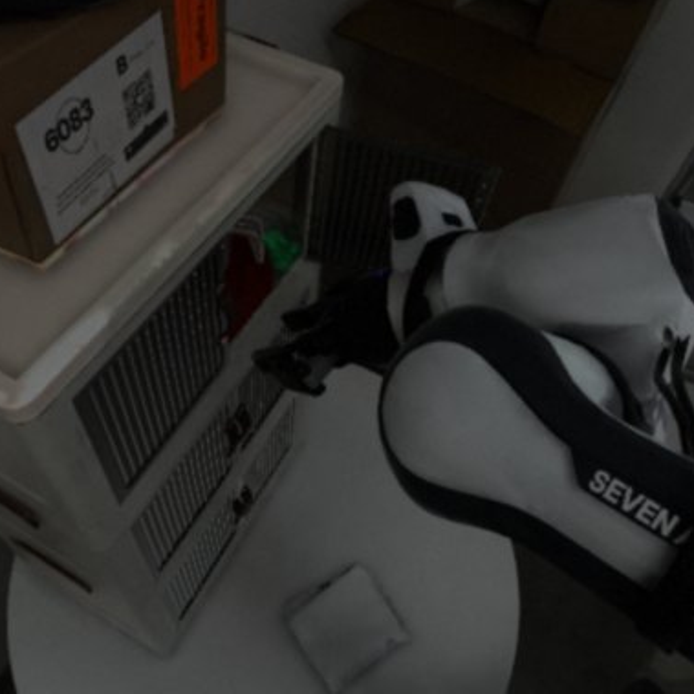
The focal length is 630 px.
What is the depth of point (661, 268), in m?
0.310
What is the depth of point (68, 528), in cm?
60.7
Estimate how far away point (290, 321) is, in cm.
59.4
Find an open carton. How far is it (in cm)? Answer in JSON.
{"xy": [557, 74], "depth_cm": 116.4}
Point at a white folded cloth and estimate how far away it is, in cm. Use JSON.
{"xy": [361, 628], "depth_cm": 107.8}
